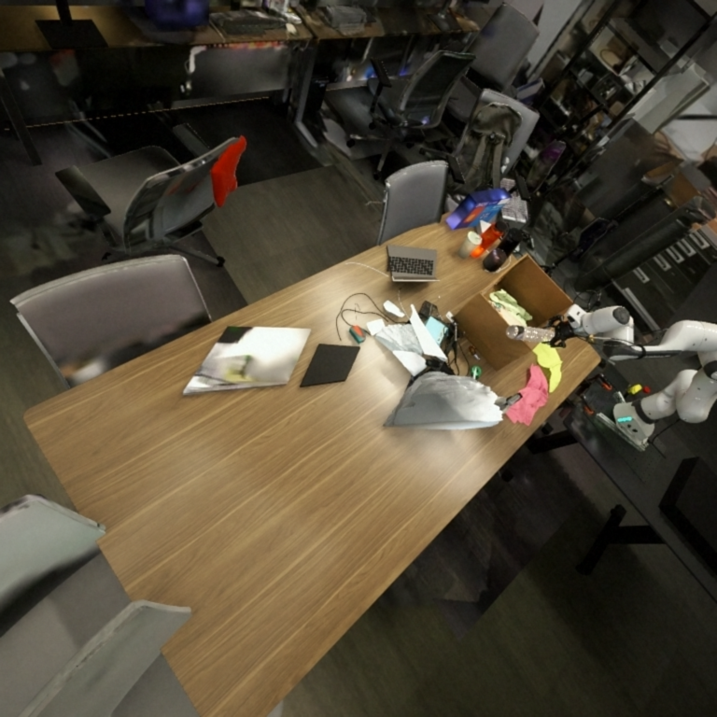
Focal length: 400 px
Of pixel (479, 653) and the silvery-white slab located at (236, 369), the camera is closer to the silvery-white slab located at (236, 369).
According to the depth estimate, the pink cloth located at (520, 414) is 197 cm from the camera.
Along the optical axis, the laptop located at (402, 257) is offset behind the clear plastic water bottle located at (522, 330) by 43 cm.
